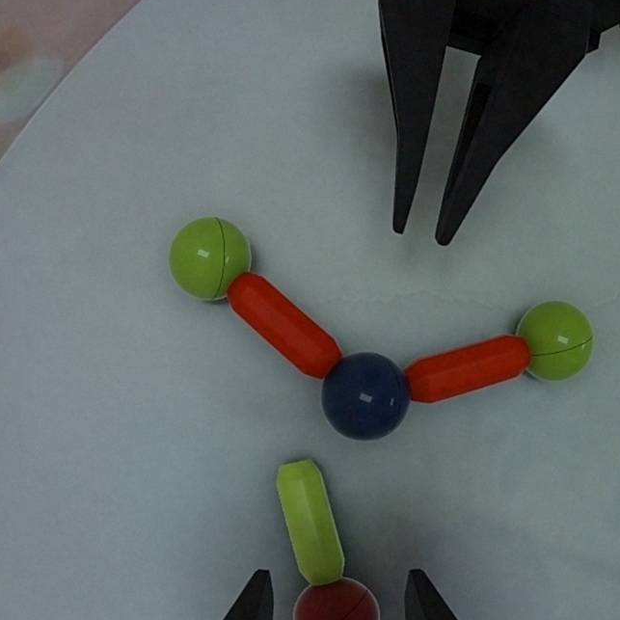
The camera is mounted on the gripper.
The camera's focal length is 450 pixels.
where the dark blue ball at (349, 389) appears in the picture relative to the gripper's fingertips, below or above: above
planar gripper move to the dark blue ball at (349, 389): 0.004m to the right, 0.020m up
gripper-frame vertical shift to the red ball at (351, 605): 0.053m down
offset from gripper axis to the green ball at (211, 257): 0.048m to the left, 0.061m up
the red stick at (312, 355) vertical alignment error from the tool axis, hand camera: 0.027m up
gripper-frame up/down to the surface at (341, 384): 0.021m up
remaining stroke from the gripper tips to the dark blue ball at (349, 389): 0.066m
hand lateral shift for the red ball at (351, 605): 0.005m to the right
